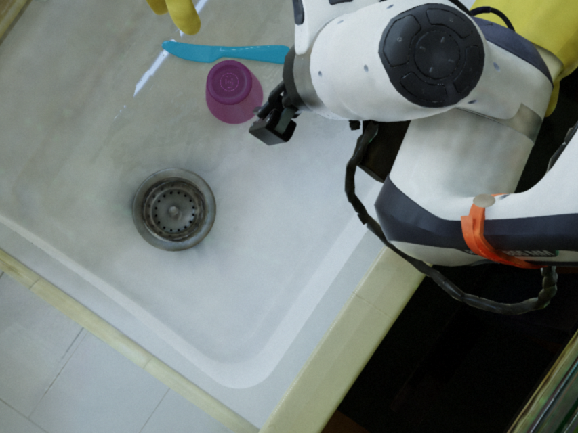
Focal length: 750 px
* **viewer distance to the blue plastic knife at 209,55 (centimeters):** 101.3
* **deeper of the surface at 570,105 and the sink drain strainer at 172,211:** surface at 570,105
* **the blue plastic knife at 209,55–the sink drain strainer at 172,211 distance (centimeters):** 21.6
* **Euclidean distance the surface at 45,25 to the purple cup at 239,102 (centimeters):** 24.6
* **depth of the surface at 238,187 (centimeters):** 100.7
